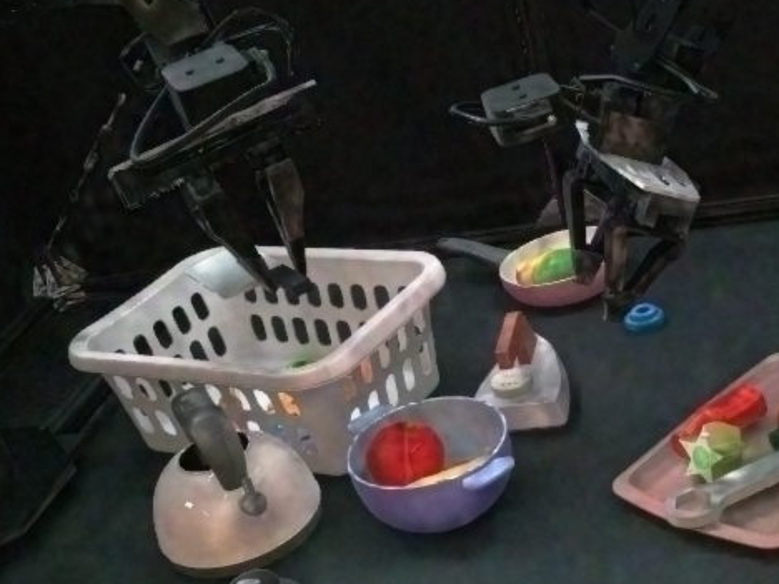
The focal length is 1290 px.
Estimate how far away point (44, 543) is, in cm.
101.2
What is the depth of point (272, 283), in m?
0.900
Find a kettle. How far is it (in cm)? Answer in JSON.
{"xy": [257, 488], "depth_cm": 90.8}
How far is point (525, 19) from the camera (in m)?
1.167
